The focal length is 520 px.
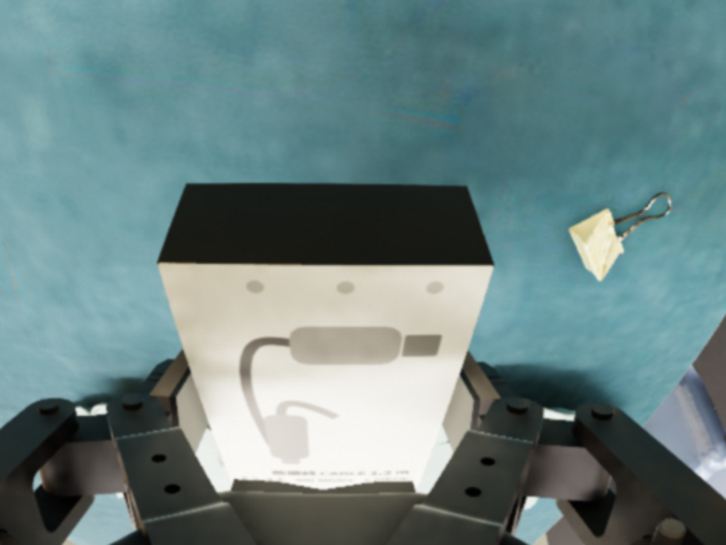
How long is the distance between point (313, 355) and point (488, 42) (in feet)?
0.437

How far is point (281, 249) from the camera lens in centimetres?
10.1

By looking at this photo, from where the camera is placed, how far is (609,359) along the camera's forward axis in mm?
326

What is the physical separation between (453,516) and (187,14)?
17.6 centimetres

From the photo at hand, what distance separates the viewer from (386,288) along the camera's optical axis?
10.4 cm

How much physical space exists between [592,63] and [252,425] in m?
0.181

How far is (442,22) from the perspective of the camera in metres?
0.171

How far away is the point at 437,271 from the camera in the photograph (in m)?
0.101

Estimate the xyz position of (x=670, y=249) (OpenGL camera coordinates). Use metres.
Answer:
(0.173, 0.010, -0.257)

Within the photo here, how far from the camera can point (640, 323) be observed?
0.301 meters

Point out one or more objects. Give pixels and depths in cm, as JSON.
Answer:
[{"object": "gold binder clip", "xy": [600, 246], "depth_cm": 23.9}]

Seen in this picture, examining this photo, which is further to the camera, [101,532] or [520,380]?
[101,532]

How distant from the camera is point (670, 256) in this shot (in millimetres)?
260

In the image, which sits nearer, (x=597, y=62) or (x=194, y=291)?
(x=194, y=291)

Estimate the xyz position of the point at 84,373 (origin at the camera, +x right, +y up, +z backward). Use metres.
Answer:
(-0.189, -0.071, -0.315)

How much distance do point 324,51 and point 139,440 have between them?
0.487ft

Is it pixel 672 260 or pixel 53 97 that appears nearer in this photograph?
pixel 53 97

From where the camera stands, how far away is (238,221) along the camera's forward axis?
0.106 m
